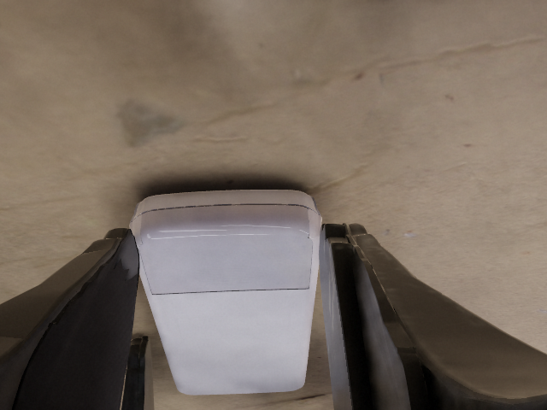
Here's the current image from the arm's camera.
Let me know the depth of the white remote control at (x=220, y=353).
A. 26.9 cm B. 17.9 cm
A
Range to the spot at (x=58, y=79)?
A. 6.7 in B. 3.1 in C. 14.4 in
A
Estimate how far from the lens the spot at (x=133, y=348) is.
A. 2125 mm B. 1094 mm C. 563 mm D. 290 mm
D
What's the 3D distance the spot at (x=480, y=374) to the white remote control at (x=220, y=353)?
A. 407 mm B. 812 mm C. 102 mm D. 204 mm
D
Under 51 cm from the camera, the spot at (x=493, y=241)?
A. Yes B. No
A
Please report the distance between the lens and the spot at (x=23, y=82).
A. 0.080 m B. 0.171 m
B
